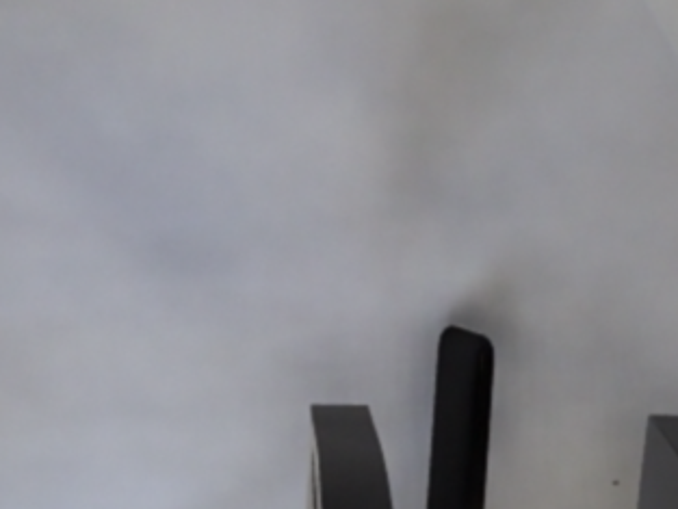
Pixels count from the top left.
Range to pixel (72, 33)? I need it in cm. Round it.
Pixel (72, 33) sits about 15 cm away.

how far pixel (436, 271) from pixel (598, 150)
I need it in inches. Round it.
They're about 1 in apart.

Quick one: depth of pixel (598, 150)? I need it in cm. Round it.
About 17 cm from the camera.

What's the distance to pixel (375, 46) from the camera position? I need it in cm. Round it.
Its depth is about 16 cm.

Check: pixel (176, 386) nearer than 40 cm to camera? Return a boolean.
true

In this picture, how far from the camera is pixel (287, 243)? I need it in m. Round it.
Around 0.17 m.

